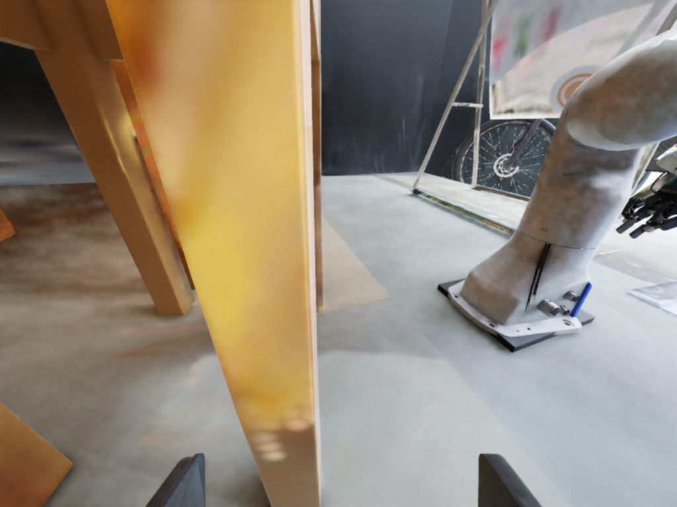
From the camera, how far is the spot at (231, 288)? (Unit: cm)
It's roughly 8.5 cm from the lens.
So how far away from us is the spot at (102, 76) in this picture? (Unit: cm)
26.2 cm, roughly.
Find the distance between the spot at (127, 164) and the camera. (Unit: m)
The spot at (127, 164) sits about 0.296 m away.
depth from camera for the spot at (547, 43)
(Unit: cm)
Looks like 81.3 cm.
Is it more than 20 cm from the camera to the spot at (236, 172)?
No.
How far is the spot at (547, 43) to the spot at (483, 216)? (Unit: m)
I'd say 0.643 m.
